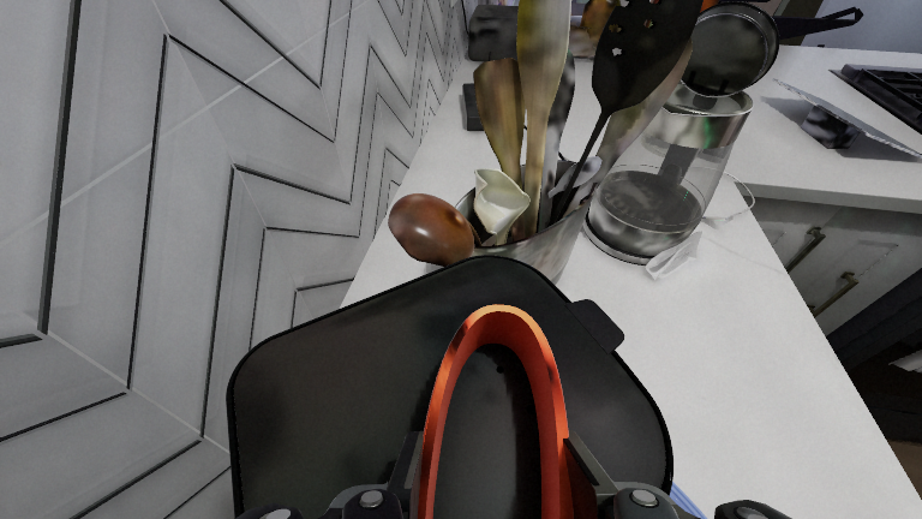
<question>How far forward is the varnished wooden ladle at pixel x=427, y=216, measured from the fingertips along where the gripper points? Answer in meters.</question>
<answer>0.135 m.</answer>
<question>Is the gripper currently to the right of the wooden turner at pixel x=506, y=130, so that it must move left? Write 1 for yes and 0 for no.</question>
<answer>0</answer>
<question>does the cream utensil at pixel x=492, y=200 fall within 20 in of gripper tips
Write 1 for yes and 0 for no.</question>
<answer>1</answer>
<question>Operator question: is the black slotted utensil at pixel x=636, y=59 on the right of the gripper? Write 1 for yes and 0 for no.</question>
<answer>1</answer>
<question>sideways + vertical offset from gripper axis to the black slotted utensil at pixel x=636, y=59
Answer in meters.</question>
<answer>It's 0.159 m right and 0.271 m up.</answer>
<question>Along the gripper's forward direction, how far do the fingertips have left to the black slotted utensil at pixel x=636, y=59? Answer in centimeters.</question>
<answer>Still 21.1 cm.</answer>
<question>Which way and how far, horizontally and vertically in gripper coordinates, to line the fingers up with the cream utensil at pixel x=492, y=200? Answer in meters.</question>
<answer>Move 0.025 m right and 0.149 m up.</answer>
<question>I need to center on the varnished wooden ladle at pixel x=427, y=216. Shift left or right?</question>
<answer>The answer is left.</answer>
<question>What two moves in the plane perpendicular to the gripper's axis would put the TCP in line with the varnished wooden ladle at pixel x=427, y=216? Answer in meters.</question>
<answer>Go 0.034 m left and 0.106 m up.</answer>
